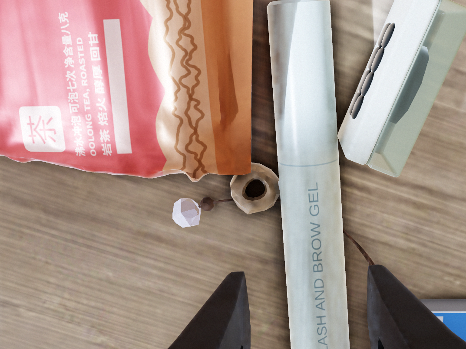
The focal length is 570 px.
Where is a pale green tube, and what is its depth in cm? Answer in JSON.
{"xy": [290, 65], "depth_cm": 12.7}
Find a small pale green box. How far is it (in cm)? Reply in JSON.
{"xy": [397, 114], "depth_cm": 11.9}
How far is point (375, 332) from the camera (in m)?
0.106
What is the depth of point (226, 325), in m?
0.088
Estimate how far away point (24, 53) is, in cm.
11.7
